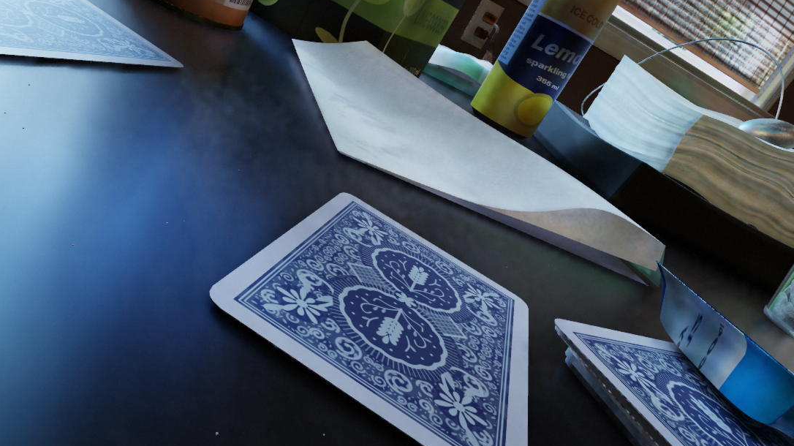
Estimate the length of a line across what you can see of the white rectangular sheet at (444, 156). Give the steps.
Physical span ≈ 18.6 cm
Edges: (300, 61), (625, 276)
Span in the image = sqrt((625 - 300)^2 + (276 - 61)^2) = 390 px
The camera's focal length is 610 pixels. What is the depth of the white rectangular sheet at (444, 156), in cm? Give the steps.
Distance = focal length * physical span / span in the image = 610 * 18.6 / 390 = 29.1 cm
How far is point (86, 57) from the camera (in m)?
0.182
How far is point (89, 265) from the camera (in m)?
0.101
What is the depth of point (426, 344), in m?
0.127
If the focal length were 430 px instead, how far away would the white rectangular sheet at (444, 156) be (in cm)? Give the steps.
Distance = focal length * physical span / span in the image = 430 * 18.6 / 390 = 20.5 cm
